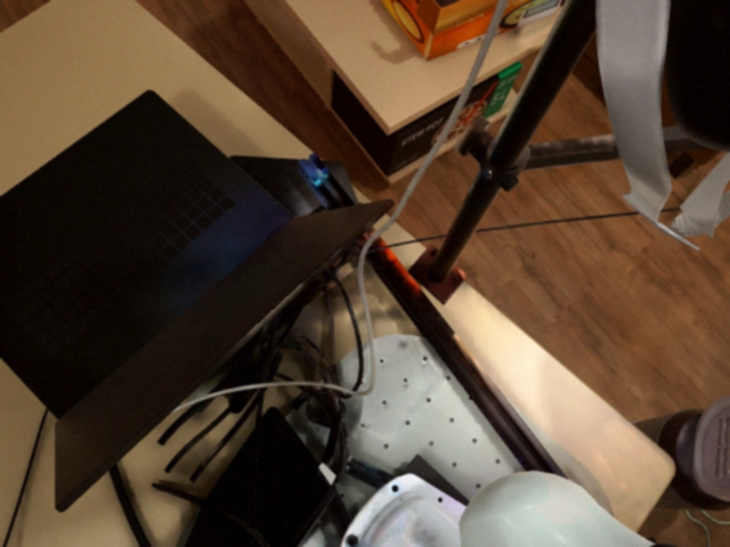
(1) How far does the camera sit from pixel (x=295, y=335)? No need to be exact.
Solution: Around 0.83 m.
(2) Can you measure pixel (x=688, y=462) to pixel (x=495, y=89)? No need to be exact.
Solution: Around 1.04 m.
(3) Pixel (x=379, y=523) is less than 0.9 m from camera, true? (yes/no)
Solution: Yes.
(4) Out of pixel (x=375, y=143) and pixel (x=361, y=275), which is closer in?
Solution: Pixel (x=361, y=275).
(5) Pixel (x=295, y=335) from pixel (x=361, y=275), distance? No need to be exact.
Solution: Around 0.29 m.
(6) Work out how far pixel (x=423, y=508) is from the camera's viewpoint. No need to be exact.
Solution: Around 0.69 m.
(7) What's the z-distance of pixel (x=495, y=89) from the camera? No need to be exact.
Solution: Around 1.69 m.
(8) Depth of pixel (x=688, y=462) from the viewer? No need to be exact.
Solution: Around 1.30 m.
